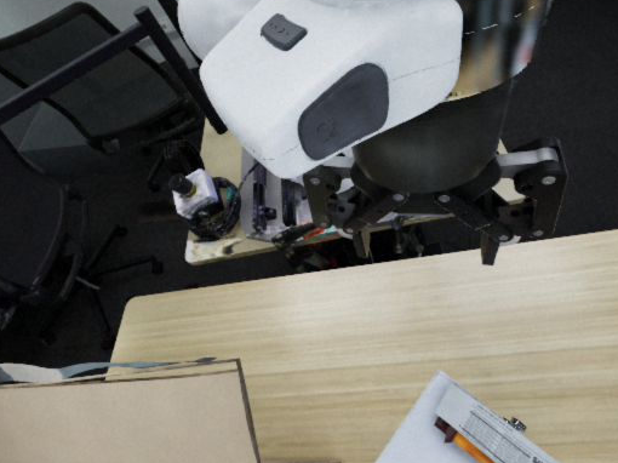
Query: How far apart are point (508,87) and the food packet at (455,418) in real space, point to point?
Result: 29.5 centimetres
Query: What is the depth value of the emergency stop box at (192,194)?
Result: 70.8 centimetres
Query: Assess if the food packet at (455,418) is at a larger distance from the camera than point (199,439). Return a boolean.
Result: True
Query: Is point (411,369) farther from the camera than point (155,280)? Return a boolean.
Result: False
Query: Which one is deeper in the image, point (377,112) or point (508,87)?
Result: Point (508,87)
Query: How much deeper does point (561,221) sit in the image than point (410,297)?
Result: 77.9 centimetres
